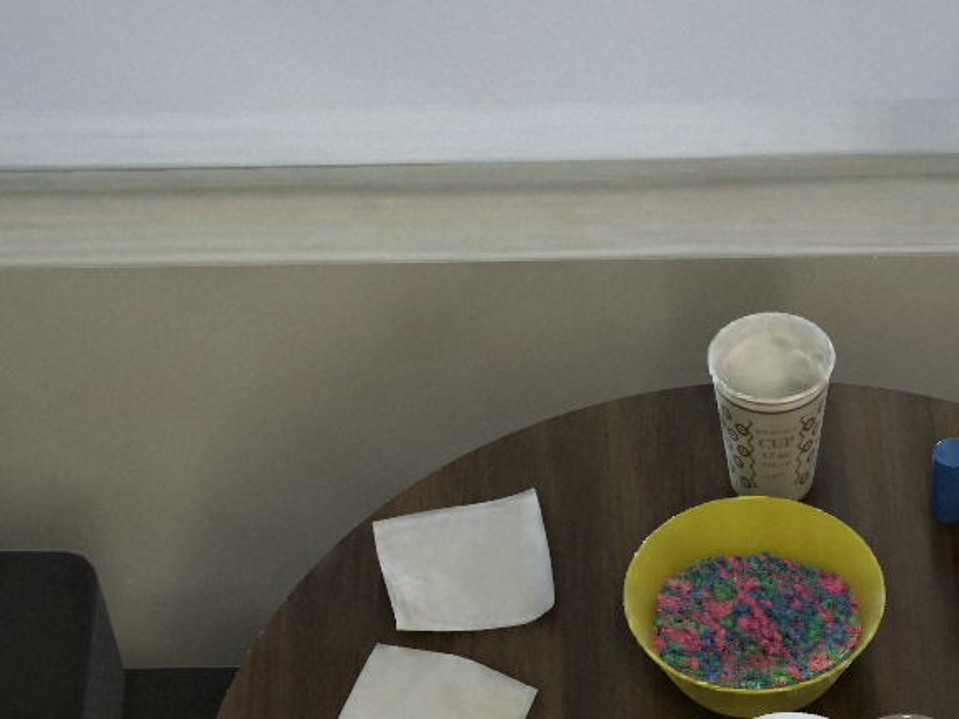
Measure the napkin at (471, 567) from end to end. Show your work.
Real span: about 11.7 cm
Edges: (386, 585), (549, 551)
Span in pixels = sqrt((549 - 386)^2 + (585 - 551)^2) = 167 px
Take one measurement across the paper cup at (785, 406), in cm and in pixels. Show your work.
Real span: about 7.5 cm
Edges: (717, 400), (823, 410)
Span in pixels = sqrt((823 - 717)^2 + (410 - 400)^2) = 106 px
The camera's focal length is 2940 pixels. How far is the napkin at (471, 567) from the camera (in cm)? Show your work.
Depth = focal length * real span / span in pixels = 2940 * 11.7 / 167 = 206.0 cm
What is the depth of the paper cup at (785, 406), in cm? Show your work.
Depth = focal length * real span / span in pixels = 2940 * 7.5 / 106 = 208.0 cm
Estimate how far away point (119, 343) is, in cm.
268.0
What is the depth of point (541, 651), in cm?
203.3
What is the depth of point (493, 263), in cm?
259.9
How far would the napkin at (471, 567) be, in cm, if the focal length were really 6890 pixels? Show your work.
Depth = focal length * real span / span in pixels = 6890 * 11.7 / 167 = 482.7 cm
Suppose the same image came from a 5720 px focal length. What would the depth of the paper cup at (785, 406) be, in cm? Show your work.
Depth = focal length * real span / span in pixels = 5720 * 7.5 / 106 = 404.7 cm
